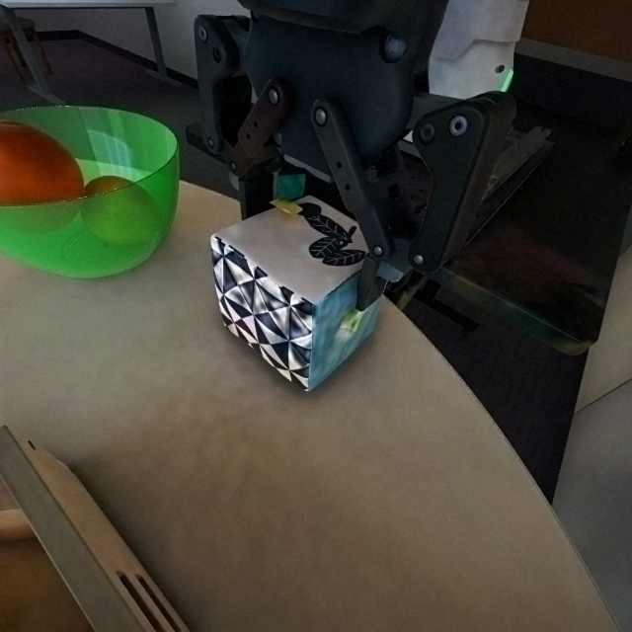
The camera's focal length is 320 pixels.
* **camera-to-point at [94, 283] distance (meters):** 0.251
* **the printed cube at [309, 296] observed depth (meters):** 0.149
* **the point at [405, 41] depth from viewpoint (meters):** 0.097
